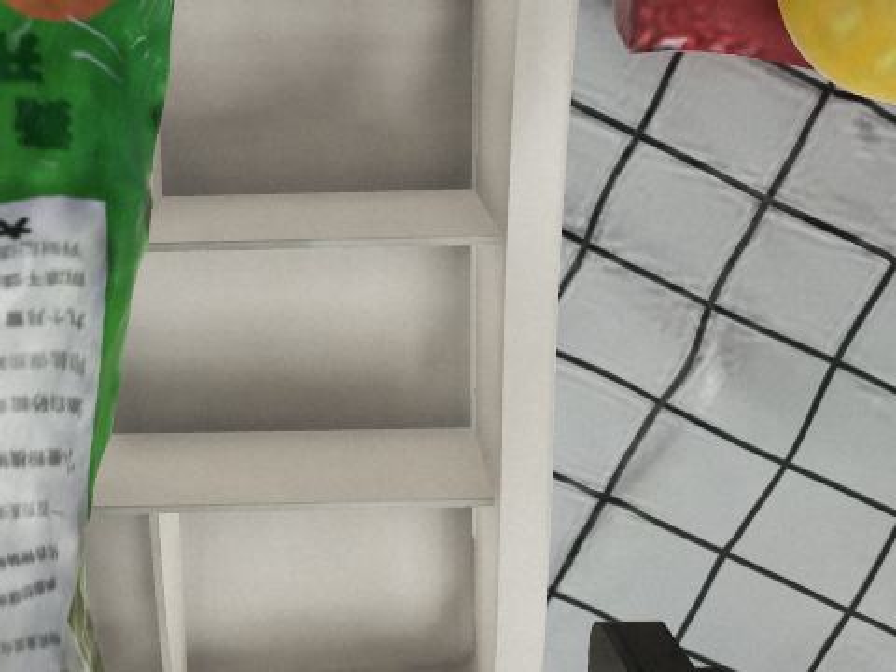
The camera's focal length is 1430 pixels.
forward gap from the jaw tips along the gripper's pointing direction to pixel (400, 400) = 119 mm.
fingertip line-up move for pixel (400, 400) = Right by 20 mm, up by 8 mm.
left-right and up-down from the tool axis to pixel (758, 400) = Right by 150 mm, down by 35 mm.
